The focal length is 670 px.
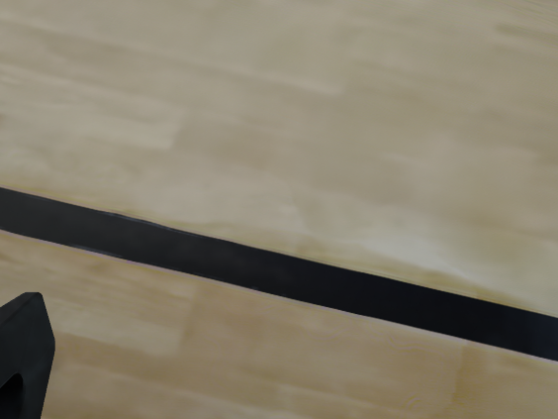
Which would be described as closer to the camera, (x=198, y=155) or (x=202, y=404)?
(x=202, y=404)

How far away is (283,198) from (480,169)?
186 mm

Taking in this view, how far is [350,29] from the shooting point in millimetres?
715

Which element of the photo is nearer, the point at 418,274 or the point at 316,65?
the point at 418,274

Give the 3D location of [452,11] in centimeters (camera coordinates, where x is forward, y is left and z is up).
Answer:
(75.6, -19.8, 22.5)

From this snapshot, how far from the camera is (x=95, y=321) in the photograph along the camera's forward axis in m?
0.469

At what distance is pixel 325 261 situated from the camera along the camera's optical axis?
1.709ft

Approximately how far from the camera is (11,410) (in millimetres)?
113

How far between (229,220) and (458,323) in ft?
0.639

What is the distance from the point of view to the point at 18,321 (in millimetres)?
112

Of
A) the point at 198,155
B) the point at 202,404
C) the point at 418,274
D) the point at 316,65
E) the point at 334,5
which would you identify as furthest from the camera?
the point at 334,5

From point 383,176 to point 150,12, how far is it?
30.6cm

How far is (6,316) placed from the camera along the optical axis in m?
0.109

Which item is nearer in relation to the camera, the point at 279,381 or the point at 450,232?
the point at 279,381

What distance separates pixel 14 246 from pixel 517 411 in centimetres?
38.1

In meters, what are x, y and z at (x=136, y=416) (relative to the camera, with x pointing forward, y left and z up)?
(0.430, 0.091, -0.132)

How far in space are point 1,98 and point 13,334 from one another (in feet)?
1.771

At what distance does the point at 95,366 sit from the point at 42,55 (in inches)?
12.96

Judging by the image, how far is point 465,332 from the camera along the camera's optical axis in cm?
49.3

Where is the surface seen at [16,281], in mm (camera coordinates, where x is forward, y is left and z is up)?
(483, 188, -52)

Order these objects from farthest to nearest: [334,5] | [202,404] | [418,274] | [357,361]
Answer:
[334,5] > [418,274] > [357,361] > [202,404]

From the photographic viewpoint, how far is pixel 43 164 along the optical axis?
0.554 m

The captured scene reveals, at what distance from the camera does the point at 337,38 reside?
2.305 ft
